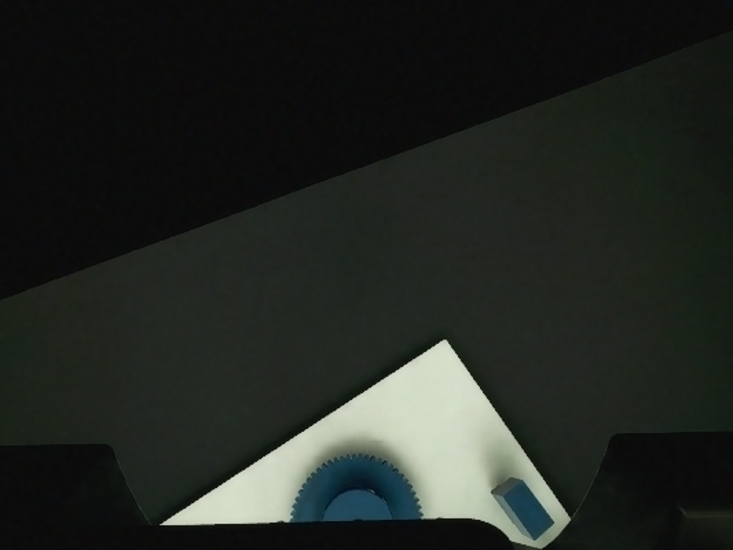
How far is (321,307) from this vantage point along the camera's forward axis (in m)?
0.265

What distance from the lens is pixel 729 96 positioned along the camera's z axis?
1.079 feet

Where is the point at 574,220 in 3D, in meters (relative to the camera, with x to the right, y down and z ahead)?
(0.129, -0.034, 0.291)

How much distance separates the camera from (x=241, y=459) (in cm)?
23.6

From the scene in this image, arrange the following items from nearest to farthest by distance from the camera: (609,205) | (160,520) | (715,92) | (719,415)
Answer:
(160,520) → (719,415) → (609,205) → (715,92)

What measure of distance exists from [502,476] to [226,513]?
13.6cm

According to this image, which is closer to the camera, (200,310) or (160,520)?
(160,520)

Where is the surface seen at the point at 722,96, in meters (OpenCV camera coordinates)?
(0.250, -0.125, 0.329)

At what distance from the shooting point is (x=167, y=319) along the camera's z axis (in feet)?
0.851

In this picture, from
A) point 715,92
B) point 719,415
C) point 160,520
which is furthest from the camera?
point 715,92

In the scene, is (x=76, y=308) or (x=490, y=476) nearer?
(x=490, y=476)

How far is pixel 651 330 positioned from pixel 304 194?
219mm

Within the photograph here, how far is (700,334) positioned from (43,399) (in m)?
0.364

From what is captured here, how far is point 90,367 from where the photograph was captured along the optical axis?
9.80 inches

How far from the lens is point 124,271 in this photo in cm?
26.8

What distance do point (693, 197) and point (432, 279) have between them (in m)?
0.181

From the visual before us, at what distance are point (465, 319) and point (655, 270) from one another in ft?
0.399

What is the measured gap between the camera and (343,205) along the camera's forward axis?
11.31 inches

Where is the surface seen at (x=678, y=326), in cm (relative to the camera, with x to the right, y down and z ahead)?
(18.0, 3.0, 27.0)

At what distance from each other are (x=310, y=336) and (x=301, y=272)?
0.038 meters

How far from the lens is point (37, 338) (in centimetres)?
25.3

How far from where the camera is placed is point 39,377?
0.808 feet
